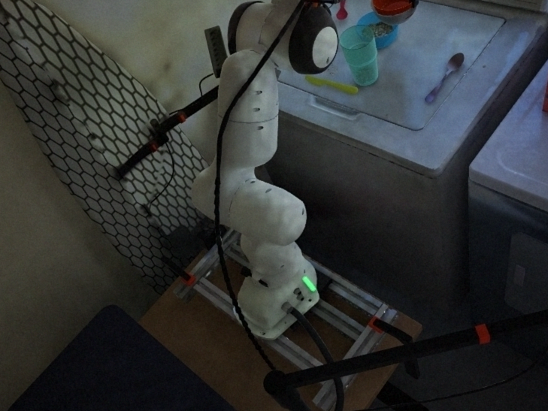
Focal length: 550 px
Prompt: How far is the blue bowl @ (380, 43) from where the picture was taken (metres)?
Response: 1.50

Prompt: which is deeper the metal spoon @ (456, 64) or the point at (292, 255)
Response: metal spoon @ (456, 64)

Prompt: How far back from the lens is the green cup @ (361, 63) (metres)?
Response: 1.39

